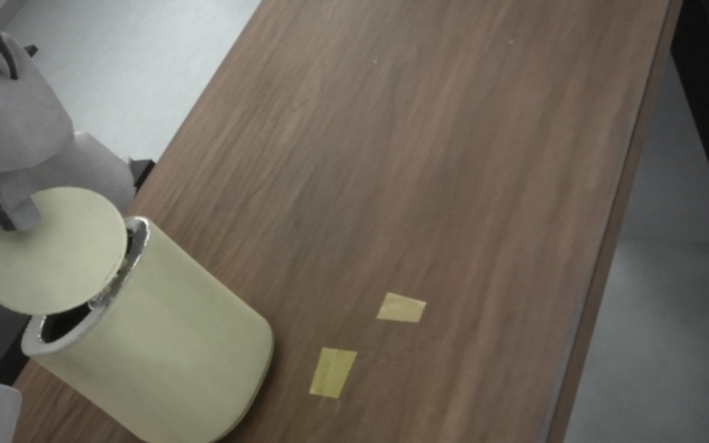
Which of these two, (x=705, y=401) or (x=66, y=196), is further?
(x=705, y=401)

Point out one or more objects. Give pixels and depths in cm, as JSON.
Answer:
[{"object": "cream colored bin", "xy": [140, 343], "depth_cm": 53.8}]

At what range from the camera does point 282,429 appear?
23.34 inches

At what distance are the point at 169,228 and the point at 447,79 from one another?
34.2 centimetres

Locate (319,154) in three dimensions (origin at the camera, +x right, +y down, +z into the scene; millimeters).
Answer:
(-35, -68, 795)

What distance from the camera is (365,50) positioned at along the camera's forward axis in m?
0.88

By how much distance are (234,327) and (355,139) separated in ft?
0.84

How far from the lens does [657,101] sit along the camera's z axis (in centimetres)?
114.8

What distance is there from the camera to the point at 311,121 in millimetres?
842

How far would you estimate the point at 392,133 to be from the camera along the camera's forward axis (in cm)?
75.3

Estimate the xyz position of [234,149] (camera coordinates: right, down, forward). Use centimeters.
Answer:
(-13.8, -8.3, 89.2)

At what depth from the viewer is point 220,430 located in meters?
0.60

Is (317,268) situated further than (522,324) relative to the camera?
Yes

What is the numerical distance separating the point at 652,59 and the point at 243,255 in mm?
405

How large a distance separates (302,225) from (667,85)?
25.80 inches

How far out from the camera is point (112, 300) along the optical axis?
51.9 cm

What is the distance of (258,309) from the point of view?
69.4cm

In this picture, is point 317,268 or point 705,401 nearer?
point 317,268
